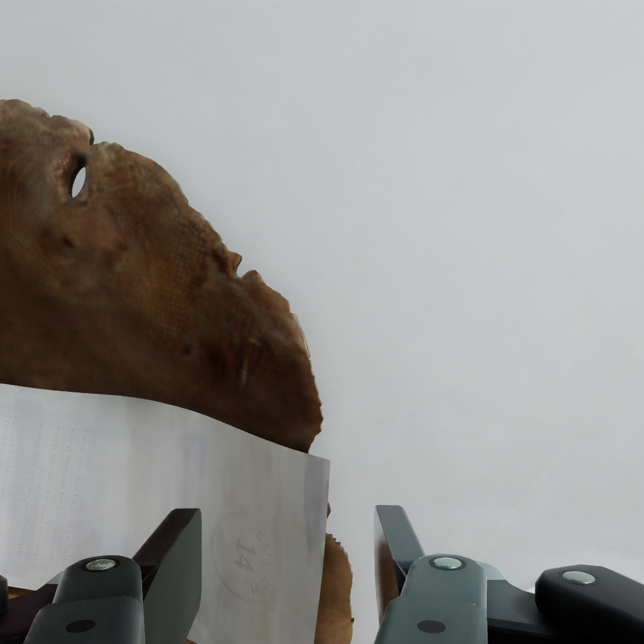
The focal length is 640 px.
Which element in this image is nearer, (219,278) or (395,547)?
(395,547)

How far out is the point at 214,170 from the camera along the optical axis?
9.99 inches

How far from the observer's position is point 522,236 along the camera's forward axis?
0.24 metres

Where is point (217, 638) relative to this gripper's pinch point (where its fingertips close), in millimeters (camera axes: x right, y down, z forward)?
(-27, 53, 69)

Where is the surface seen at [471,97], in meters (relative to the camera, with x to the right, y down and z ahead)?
(0.057, -0.085, 0.244)

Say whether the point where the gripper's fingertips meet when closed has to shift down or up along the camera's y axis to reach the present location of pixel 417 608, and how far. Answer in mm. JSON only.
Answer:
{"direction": "up", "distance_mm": 19}

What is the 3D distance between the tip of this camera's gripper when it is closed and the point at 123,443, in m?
0.11

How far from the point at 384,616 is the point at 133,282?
160mm

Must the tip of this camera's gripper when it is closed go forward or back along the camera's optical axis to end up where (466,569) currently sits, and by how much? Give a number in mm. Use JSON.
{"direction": "back", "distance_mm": 48}

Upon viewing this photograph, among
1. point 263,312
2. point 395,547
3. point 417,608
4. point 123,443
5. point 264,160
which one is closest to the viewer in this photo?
point 417,608

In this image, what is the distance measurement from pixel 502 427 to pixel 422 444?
0.03 meters

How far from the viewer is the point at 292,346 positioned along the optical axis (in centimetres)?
19.2

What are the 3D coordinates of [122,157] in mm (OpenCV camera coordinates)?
(-61, -51, 198)

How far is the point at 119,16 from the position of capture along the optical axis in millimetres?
259

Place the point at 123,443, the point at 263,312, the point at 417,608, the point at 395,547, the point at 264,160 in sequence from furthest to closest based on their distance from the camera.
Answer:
the point at 264,160 > the point at 123,443 > the point at 263,312 > the point at 395,547 > the point at 417,608

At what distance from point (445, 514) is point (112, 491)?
0.12 m

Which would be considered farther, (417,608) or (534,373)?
(534,373)

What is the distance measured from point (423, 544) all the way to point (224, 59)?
0.20 metres

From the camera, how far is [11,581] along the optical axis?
243mm

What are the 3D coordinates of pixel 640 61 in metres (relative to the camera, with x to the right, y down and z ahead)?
(0.118, -0.096, 0.238)

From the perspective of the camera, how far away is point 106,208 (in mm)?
204

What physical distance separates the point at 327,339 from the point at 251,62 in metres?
0.11

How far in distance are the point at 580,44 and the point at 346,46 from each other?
3.44 inches

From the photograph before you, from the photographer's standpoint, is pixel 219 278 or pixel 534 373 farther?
pixel 534 373

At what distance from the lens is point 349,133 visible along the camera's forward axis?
0.25 metres

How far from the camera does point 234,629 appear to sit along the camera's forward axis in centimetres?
20.9

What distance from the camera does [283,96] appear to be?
0.825 ft
